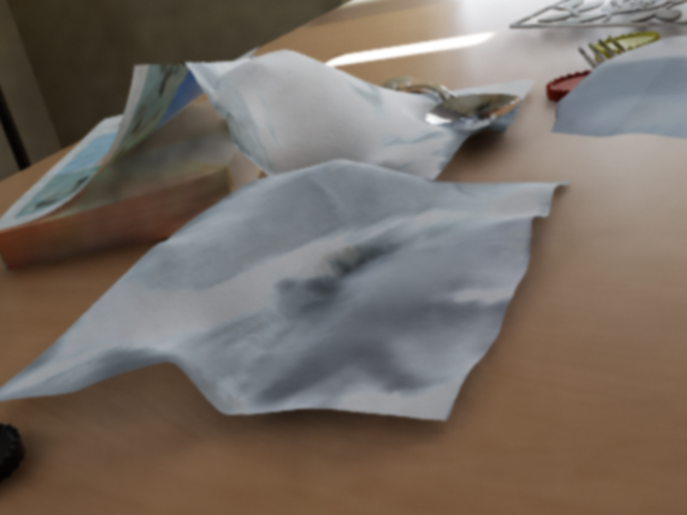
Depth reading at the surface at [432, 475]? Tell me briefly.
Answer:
Roughly 21.1 cm from the viewpoint.
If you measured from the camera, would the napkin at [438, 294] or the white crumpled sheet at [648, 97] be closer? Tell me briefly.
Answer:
The napkin sits closer.
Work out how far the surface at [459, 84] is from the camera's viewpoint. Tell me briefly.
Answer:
54.4 cm or so.
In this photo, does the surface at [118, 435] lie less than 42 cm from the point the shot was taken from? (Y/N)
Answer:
Y
